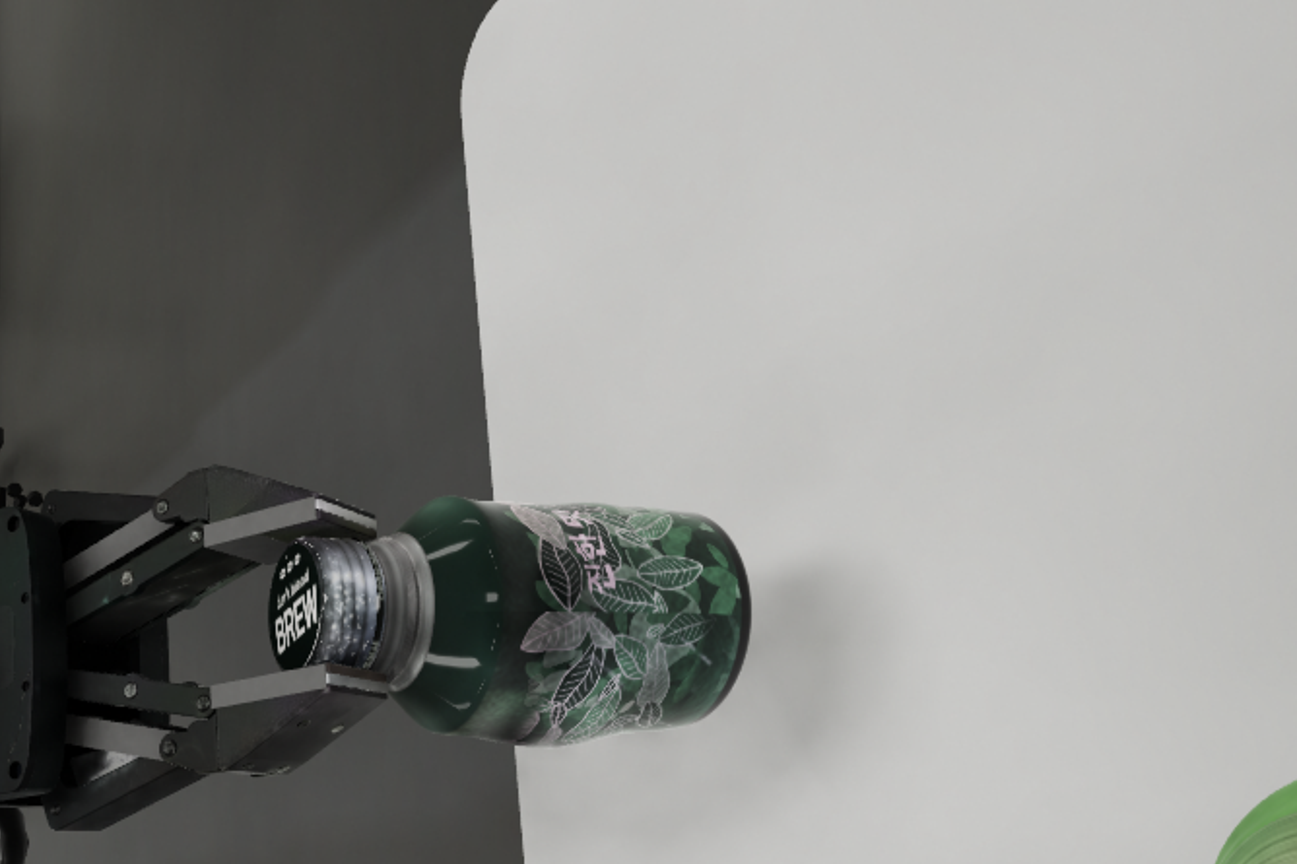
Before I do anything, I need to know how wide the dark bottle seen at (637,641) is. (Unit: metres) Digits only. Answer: 0.069
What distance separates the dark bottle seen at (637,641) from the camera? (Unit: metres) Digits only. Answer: 0.364
